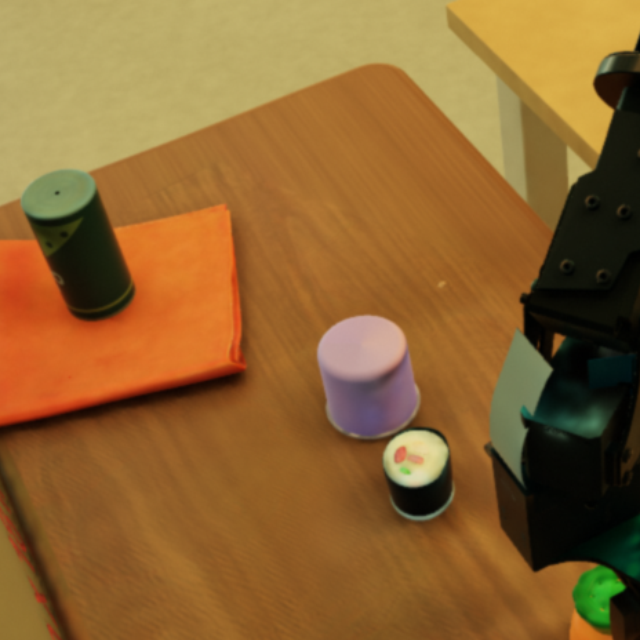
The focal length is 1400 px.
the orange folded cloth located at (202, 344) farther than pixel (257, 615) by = 12.1cm
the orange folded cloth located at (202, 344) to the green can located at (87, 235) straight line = 8.3cm
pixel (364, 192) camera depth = 85.9cm
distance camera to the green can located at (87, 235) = 76.2cm
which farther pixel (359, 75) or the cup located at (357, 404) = pixel (359, 75)
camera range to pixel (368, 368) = 68.9cm
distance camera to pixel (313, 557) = 67.0cm
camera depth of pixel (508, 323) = 76.0cm
